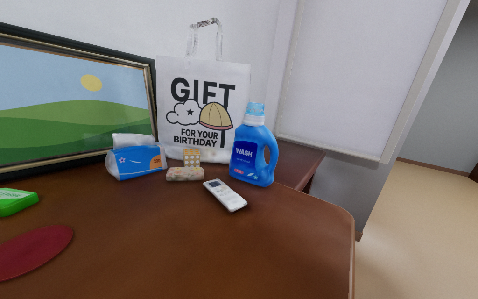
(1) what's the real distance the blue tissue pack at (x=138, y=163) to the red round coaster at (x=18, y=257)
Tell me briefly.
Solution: Around 26.3 centimetres, point to point.
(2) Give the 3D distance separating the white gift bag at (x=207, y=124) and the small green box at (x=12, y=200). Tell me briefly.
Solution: The distance is about 45.6 centimetres.
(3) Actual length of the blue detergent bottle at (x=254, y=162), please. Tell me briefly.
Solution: Looks like 20.1 centimetres.
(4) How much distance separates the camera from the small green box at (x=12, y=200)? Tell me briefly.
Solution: 30.3 centimetres.
